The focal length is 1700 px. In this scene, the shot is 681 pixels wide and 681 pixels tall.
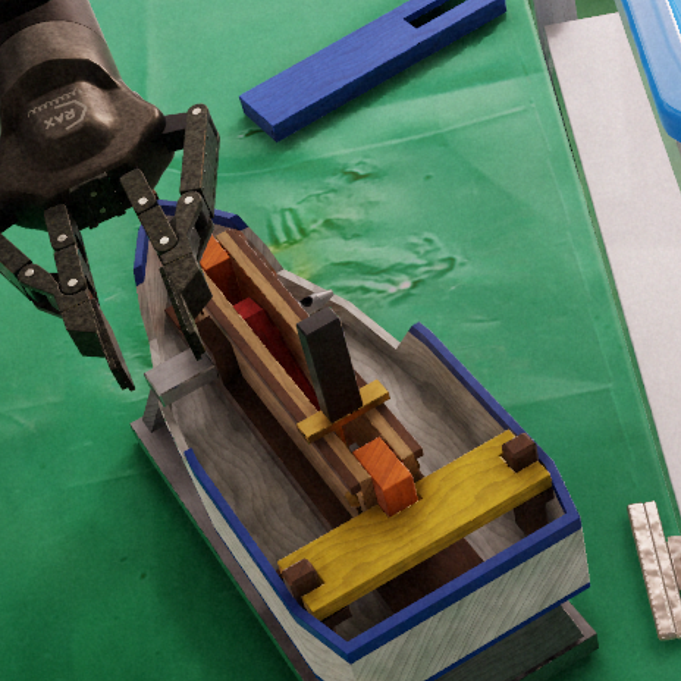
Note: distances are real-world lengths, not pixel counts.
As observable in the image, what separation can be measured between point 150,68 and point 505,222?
302mm

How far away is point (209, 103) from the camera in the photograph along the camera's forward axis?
3.603ft

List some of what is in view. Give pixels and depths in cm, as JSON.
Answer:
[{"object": "thwart", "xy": [485, 496], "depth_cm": 68.7}, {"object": "blue slotted plank", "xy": [350, 55], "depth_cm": 108.0}, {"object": "orange block", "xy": [392, 483], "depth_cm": 68.1}, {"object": "silver binder clip", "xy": [674, 561], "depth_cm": 78.4}, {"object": "black handle", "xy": [320, 342], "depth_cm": 67.0}]

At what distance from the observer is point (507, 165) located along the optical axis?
100.1 cm

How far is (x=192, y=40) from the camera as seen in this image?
1.151 metres

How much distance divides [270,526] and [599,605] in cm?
15.6

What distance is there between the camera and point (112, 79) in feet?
2.470

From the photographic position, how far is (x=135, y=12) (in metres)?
1.188

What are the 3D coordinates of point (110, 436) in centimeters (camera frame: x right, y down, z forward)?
(-12.4, 5.2, 91.1)

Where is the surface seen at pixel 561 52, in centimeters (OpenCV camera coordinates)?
(16.0, -21.0, 124.9)

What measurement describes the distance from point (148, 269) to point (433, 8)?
1.165 ft

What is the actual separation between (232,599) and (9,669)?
4.49 inches

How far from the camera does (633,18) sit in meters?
0.532

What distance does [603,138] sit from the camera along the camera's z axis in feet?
3.853

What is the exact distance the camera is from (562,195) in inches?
38.34
